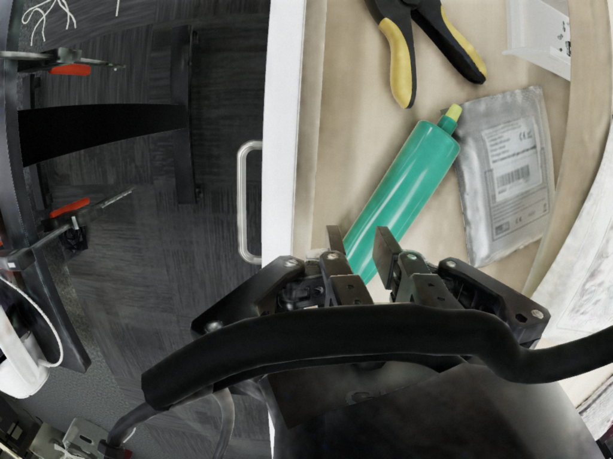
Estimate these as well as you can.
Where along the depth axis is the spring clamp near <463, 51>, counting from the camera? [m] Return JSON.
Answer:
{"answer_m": 0.181}
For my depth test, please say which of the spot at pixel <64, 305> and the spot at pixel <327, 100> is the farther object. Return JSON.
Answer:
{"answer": "spot at pixel <64, 305>"}
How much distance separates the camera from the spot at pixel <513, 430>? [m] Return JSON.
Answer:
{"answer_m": 0.025}
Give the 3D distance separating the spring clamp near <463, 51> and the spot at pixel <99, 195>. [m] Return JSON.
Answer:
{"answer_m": 1.258}
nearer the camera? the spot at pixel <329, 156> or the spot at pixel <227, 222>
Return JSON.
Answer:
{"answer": "spot at pixel <329, 156>"}
